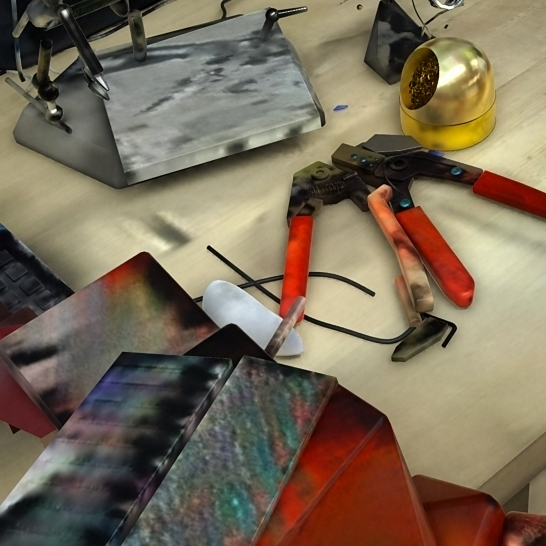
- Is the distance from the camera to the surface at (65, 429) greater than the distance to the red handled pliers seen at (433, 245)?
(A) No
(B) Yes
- (A) No
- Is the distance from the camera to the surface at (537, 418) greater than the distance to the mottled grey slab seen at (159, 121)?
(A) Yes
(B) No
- (B) No
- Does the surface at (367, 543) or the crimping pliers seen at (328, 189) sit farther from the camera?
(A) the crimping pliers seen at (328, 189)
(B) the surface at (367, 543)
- (A) the crimping pliers seen at (328, 189)
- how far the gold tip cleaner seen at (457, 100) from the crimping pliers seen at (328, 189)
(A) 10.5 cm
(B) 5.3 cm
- (A) 10.5 cm
